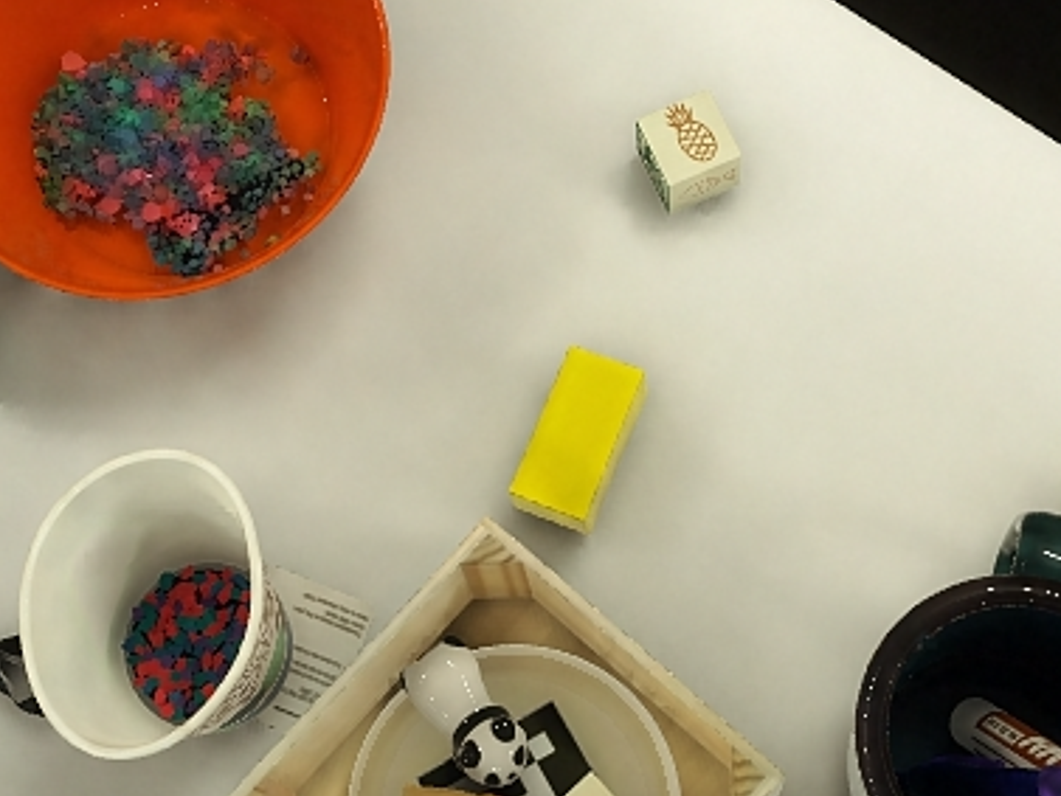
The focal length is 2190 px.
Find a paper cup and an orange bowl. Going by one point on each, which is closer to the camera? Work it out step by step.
Paper cup: at (116, 518), depth ≈ 73.1 cm
Orange bowl: at (316, 4), depth ≈ 83.7 cm
Compare the depths: 73.1 < 83.7
Closer: paper cup
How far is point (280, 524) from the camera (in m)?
0.81
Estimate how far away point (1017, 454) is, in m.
0.80
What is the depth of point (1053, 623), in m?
0.70
